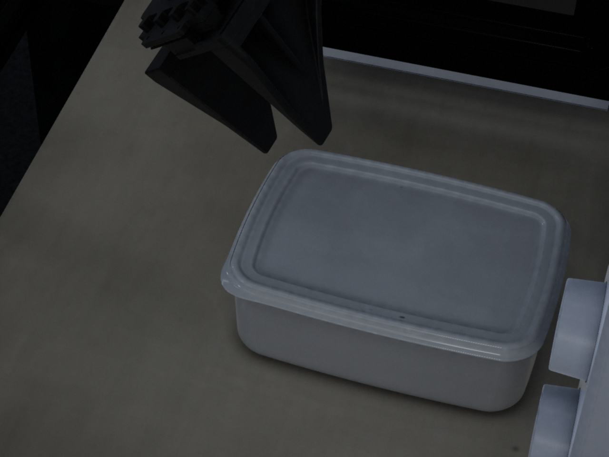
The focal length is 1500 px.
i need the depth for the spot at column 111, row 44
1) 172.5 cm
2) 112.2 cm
2) 112.2 cm
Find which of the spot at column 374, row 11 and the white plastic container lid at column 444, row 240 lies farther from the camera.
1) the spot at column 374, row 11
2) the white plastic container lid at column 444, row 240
1) the spot at column 374, row 11
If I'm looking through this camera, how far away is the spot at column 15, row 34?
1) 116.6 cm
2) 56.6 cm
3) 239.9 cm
1) 116.6 cm
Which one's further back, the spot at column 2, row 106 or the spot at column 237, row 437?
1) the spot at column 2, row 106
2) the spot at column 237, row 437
1) the spot at column 2, row 106
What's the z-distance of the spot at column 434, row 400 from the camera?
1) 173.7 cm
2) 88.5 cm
2) 88.5 cm
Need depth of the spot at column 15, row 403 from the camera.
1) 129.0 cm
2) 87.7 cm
2) 87.7 cm
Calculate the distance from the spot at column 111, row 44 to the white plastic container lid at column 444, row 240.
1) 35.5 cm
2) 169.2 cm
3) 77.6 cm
1) 35.5 cm
